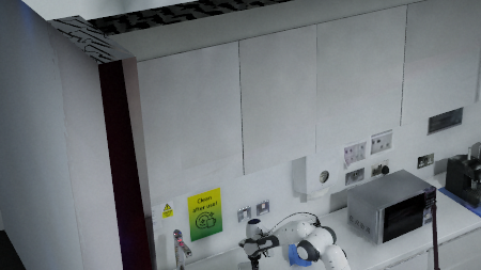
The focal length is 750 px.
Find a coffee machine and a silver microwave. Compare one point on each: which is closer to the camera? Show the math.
Coffee machine: at (459, 169), depth ≈ 474.9 cm
Silver microwave: at (389, 204), depth ≈ 427.2 cm
Compare the depths: 427.2 < 474.9
Closer: silver microwave
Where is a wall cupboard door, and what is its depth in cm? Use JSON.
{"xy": [276, 70], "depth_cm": 370.9}
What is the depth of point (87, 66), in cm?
301.7
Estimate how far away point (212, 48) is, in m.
3.47
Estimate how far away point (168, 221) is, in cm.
403.1
